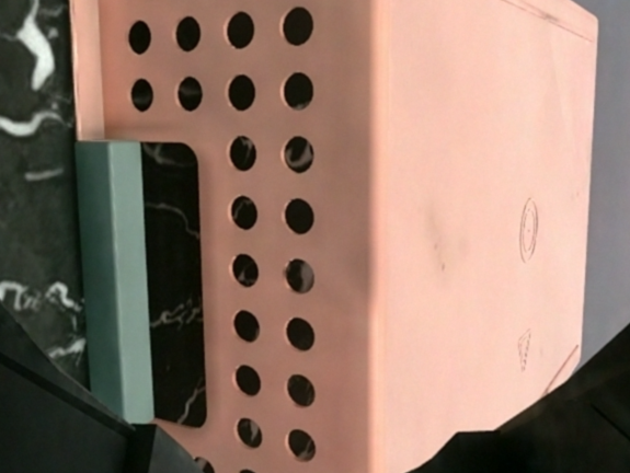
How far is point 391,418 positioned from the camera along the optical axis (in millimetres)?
174

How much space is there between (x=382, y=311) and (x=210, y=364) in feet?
0.170

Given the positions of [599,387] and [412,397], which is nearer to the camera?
[599,387]

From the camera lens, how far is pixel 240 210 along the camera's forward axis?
9.95 inches

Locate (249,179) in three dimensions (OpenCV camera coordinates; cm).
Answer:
(-1.6, -1.4, 17.3)

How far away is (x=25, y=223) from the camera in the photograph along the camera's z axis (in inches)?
6.93

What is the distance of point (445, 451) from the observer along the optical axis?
0.068 meters

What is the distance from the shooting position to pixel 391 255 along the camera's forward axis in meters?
0.166

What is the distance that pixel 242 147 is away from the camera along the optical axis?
0.251 m

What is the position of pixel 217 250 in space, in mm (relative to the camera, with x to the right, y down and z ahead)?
(-25, 4, 181)

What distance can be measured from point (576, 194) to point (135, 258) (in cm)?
24.7

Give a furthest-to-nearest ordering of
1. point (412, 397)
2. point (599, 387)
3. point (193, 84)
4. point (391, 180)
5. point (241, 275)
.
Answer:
point (241, 275)
point (193, 84)
point (412, 397)
point (391, 180)
point (599, 387)

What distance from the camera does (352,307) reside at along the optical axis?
16.6 cm

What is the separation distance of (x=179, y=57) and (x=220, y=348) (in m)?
0.076

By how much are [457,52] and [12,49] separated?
115 millimetres

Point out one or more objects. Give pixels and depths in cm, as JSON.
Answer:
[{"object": "pink basket", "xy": [479, 297], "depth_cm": 22.8}]

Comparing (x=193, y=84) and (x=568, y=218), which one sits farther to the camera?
(x=568, y=218)

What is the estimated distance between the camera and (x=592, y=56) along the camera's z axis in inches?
14.30
